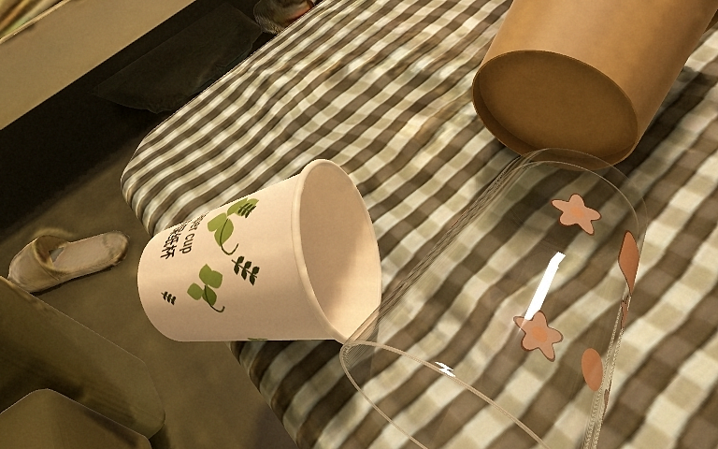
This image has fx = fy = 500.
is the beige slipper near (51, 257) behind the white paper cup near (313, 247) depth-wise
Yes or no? Yes.
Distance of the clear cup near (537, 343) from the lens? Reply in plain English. 0.121 m or so.
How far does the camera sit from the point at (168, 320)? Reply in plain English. Roughly 0.201 m from the viewpoint.
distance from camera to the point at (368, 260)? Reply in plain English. Its depth is about 0.227 m.
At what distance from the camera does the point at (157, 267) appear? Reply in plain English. 0.199 m or so.
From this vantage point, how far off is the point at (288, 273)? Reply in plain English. I'd estimate 0.168 m.
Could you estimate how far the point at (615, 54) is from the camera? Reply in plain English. Roughly 0.178 m.
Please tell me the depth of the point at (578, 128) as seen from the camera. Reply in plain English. I'd estimate 0.217 m.
